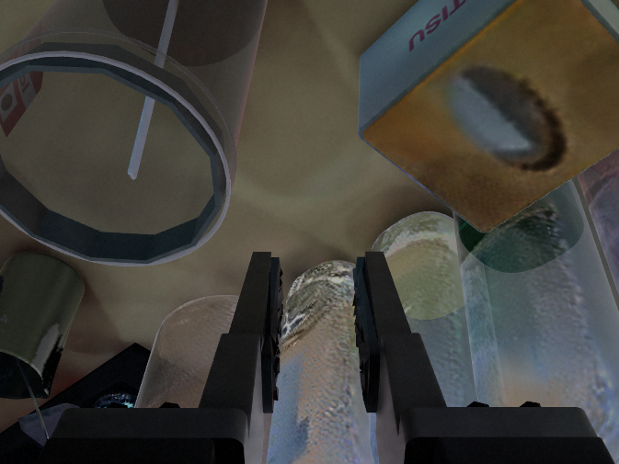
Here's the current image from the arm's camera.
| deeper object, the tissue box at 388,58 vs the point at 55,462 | the tissue box at 388,58 |
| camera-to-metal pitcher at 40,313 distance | 51.6 cm |
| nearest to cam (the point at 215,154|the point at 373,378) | the point at 373,378 |
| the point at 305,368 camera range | 46.1 cm |
